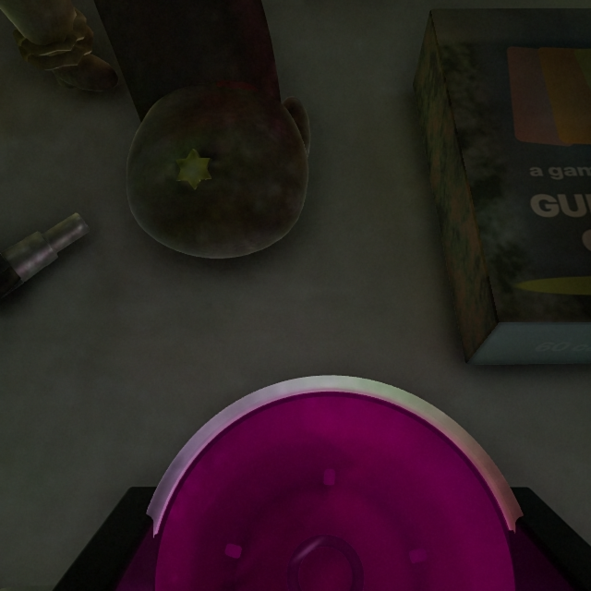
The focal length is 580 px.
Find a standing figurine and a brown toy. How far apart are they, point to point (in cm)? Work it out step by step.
Standing figurine: at (42, 23), depth: about 16.5 cm
Brown toy: at (198, 137), depth: about 12.7 cm
Gap across the image: about 6.6 cm
Depth gap = 16.5 - 12.7 = 3.8 cm
Total distance = sqrt(gap across the image^2 + depth gap^2) = sqrt(6.6^2 + 3.8^2) = 7.6 cm
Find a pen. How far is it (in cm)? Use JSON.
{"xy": [12, 270], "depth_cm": 15.1}
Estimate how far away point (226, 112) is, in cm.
13.1
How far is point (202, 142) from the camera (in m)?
0.126
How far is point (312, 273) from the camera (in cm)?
16.0
